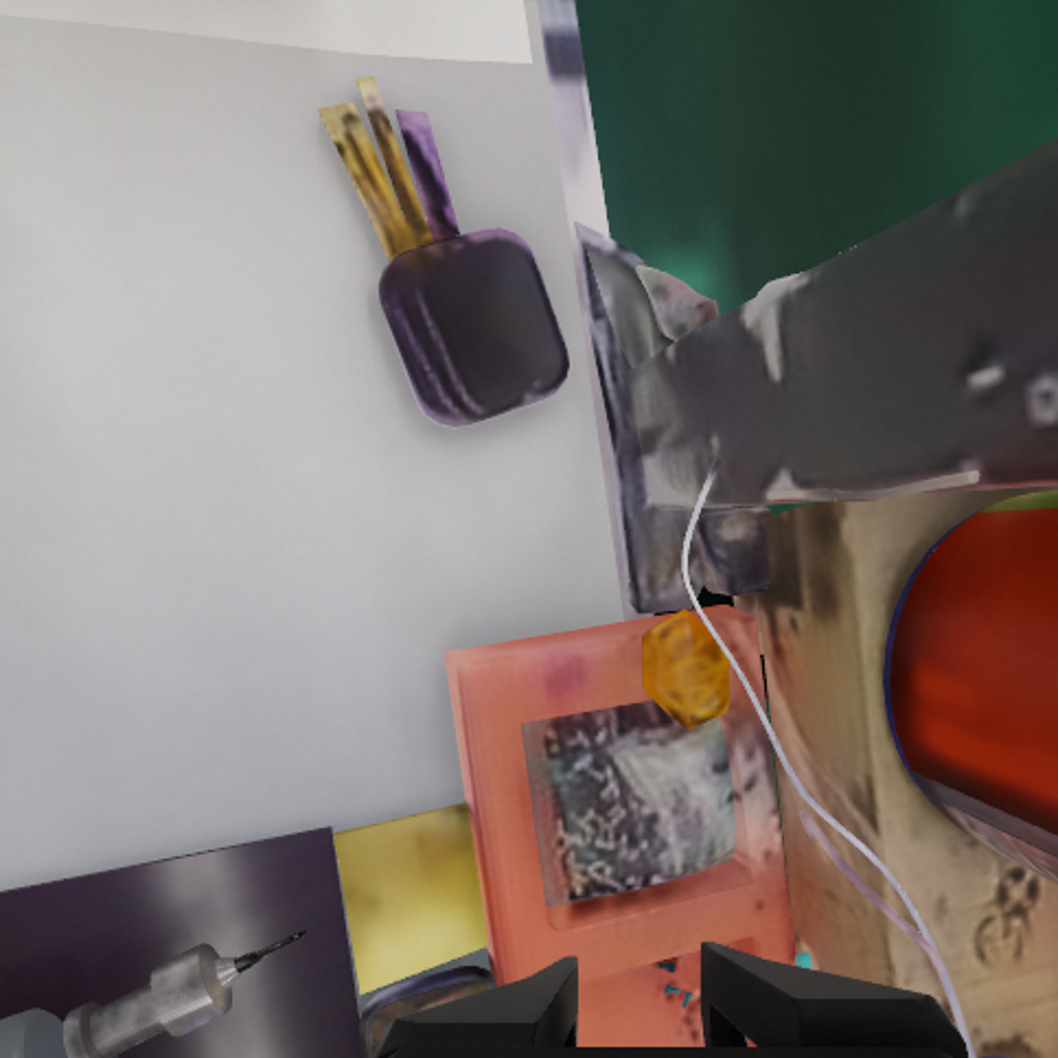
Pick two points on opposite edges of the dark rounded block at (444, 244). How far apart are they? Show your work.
Actual span ~ 8.6 cm
Edge pixels: (398, 109), (503, 413)
Span in the image = sqrt((503 - 398)**2 + (413 - 109)**2) = 322 px
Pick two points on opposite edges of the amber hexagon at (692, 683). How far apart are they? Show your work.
Actual span ~ 3.1 cm
Edge pixels: (654, 626), (715, 718)
Span in the image = sqrt((715 - 654)**2 + (718 - 626)**2) = 110 px
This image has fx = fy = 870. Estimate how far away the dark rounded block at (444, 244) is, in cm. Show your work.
Depth = focal length * actual span / span in the image = 870 * 8.6 / 322 = 23.2 cm
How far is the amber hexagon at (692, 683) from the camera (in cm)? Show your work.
Depth = focal length * actual span / span in the image = 870 * 3.1 / 110 = 24.5 cm
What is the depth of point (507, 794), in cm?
23.0
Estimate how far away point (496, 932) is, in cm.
24.2
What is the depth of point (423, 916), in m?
0.248
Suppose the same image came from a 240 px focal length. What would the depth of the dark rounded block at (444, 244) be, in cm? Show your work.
Depth = focal length * actual span / span in the image = 240 * 8.6 / 322 = 6.4 cm
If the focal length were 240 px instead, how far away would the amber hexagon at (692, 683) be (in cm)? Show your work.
Depth = focal length * actual span / span in the image = 240 * 3.1 / 110 = 6.8 cm
